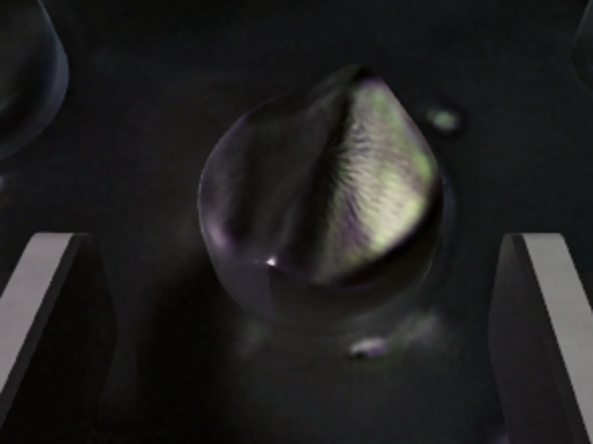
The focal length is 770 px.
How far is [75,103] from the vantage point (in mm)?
178

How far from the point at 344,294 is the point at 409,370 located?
0.077 ft

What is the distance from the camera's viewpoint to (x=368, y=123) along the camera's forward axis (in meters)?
0.142

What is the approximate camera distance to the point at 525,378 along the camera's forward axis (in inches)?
3.54

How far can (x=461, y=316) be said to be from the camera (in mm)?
149

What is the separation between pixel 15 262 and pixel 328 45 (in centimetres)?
8.5

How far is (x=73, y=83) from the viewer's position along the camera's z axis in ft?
0.593

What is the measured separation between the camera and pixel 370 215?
0.138 m

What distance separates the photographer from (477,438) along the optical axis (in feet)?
0.452

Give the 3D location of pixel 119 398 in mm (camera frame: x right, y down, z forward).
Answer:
(-33, 33, 145)

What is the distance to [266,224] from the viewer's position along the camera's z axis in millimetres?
132

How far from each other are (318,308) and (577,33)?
0.097m

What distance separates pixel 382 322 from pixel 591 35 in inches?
3.32

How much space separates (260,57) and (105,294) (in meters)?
0.090

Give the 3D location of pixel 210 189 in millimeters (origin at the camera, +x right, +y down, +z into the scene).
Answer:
(-16, -6, 144)

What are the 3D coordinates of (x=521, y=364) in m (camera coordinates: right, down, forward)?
(0.027, 0.017, 0.092)

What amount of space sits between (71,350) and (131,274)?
0.062 m

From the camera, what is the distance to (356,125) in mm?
140
